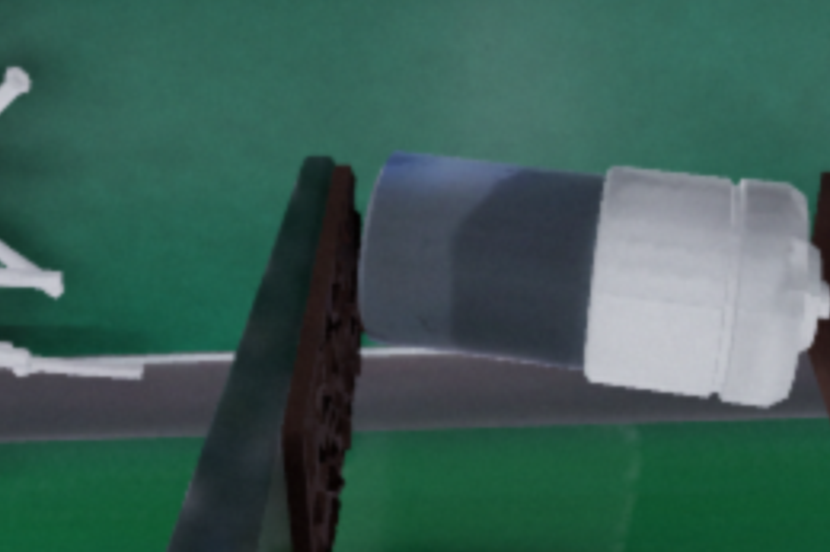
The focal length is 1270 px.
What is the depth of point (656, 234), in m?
0.146
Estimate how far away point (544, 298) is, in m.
0.147
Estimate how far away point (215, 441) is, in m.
0.114
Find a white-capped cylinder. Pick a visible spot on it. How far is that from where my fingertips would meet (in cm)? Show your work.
Where the fingertips would meet: pixel (585, 246), depth ≈ 16.4 cm
White-capped cylinder: pixel (585, 263), depth ≈ 14.7 cm
Forward = object depth − fingertip depth = 14.7 − 16.4 = -1.7 cm
Right of the fingertips ≈ -0.1 cm
Down from the fingertips ≈ 0.0 cm
Straight-line distance = √(forward² + right² + down²) = √((-1.7)² + (-0.1)² + 0.0²) = 1.7 cm
